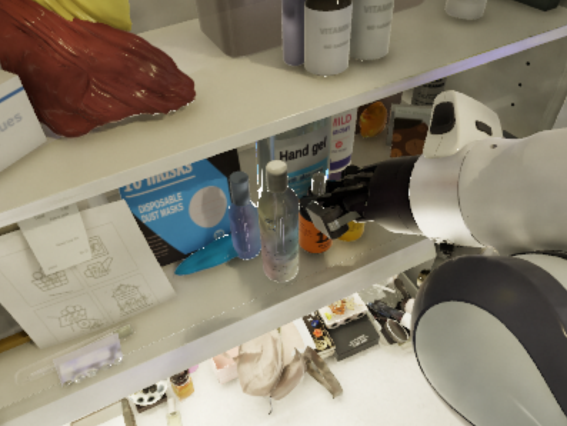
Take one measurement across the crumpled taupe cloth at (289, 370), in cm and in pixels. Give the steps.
Physical size ≈ 18.3 cm
Edges: (242, 392), (319, 357)
Size in pixels = sqrt((319 - 242)^2 + (392 - 357)^2) = 85 px
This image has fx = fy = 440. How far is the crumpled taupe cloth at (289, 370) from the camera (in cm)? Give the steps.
Distance from the camera = focal length * physical size / size in pixels = 440 * 18.3 / 85 = 94.7 cm
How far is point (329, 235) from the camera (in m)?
0.45
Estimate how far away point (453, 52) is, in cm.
47.2
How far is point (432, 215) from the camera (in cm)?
35.8
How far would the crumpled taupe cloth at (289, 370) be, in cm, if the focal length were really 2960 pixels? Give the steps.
Distance from the camera = focal length * physical size / size in pixels = 2960 * 18.3 / 85 = 637.3 cm
